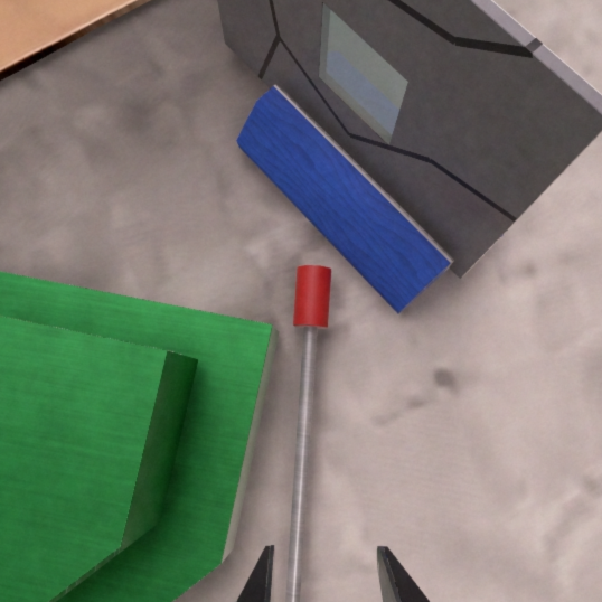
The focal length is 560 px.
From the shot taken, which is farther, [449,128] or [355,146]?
[355,146]

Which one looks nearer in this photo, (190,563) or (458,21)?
(458,21)

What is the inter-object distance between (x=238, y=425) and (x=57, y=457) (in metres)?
0.068

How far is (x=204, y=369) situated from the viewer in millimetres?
226

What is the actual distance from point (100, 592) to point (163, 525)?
0.035 meters

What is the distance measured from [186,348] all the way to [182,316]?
0.014 m

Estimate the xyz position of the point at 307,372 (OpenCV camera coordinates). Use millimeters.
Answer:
(3, 30, 237)

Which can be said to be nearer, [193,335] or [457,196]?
[457,196]

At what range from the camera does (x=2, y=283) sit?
240 millimetres

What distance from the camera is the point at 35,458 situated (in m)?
0.185

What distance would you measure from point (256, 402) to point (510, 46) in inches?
5.97

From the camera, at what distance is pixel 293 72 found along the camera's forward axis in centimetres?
23.5

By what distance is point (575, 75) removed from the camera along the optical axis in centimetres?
13.0

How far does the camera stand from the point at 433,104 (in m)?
0.175

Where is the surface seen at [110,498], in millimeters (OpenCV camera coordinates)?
(-63, 65, 181)

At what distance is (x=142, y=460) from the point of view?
0.602 feet

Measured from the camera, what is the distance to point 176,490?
218 millimetres
